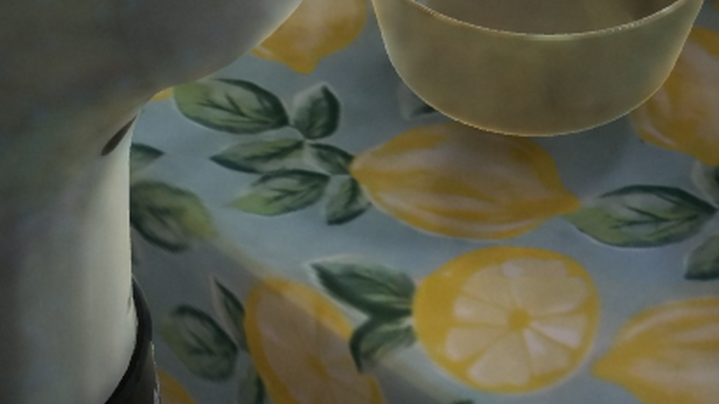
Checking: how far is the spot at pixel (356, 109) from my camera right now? About 124.1 centimeters.
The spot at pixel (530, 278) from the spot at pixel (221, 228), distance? About 12.4 centimeters.
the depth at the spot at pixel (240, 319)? About 119.1 centimeters.
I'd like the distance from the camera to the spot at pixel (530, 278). About 116.1 centimeters.
